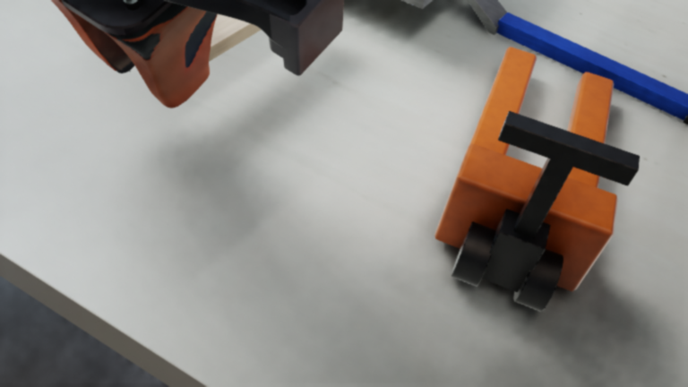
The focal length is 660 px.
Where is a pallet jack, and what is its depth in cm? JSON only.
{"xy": [546, 241], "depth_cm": 22.0}
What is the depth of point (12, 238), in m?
0.230
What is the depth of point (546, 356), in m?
0.228
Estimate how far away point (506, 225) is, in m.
0.223
